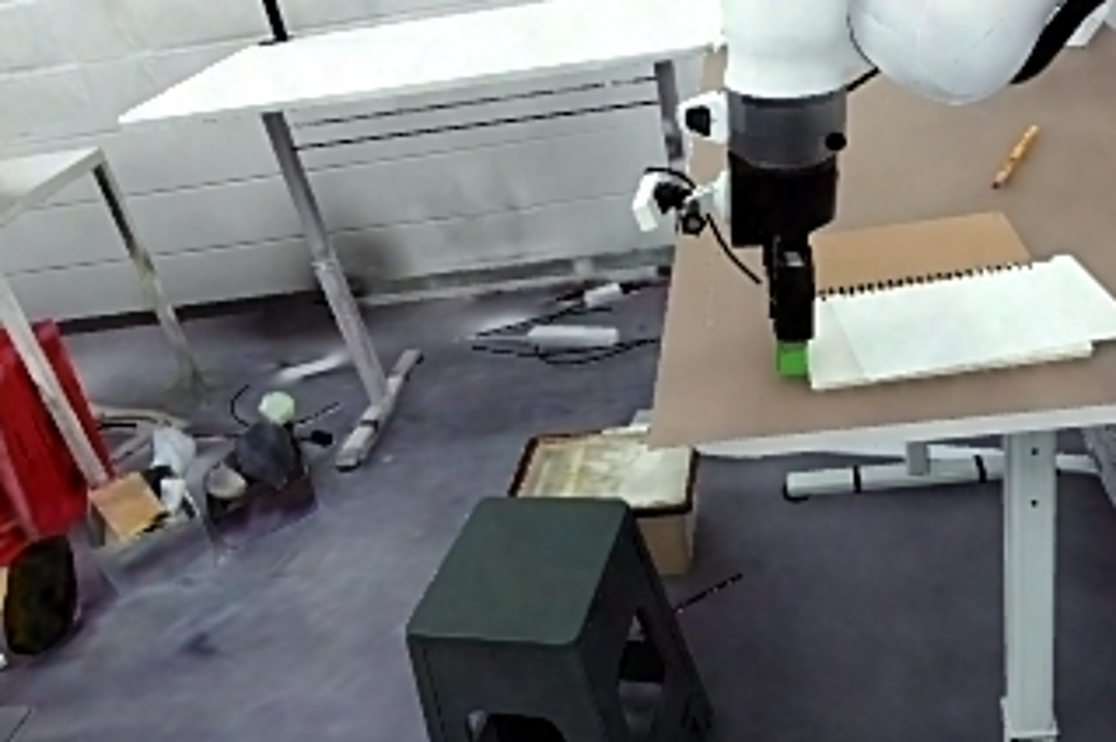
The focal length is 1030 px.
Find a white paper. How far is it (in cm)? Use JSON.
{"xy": [883, 341], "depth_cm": 81.5}
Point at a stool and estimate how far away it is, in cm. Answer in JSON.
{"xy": [558, 575], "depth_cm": 130.4}
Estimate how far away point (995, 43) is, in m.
0.619
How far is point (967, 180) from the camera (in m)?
1.090
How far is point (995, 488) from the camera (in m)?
2.016
